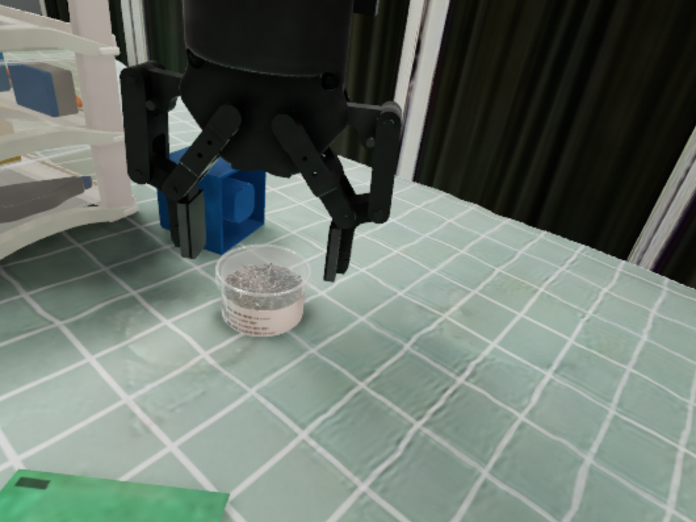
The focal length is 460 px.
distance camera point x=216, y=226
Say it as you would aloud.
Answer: Three hundred forty-seven millimetres.
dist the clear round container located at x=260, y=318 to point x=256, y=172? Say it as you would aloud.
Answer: One hundred fifty-six millimetres.
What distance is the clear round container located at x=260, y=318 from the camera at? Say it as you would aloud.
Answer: Two hundred seventy-six millimetres.
